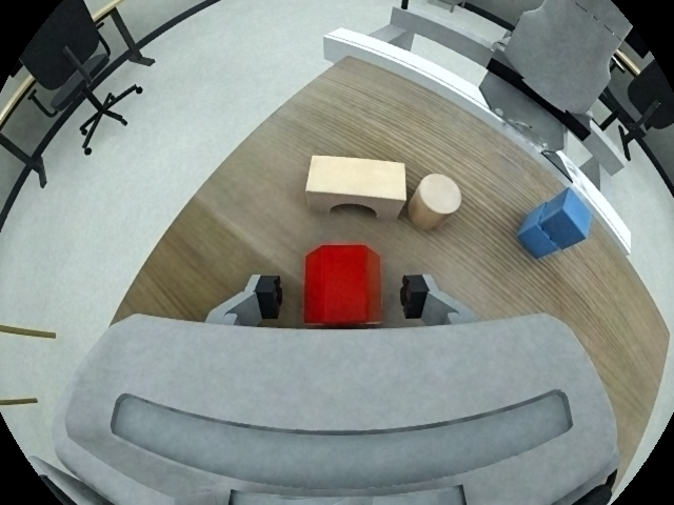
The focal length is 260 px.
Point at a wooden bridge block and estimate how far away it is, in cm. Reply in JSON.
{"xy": [348, 176], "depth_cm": 15.3}
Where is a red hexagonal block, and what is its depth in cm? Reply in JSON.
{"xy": [330, 301], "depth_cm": 12.0}
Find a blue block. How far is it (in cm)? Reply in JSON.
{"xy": [542, 242], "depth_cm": 14.9}
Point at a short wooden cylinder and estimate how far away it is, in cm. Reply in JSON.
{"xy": [434, 204], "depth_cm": 14.5}
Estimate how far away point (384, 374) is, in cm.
6.8
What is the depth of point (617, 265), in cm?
16.4
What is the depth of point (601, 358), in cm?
13.8
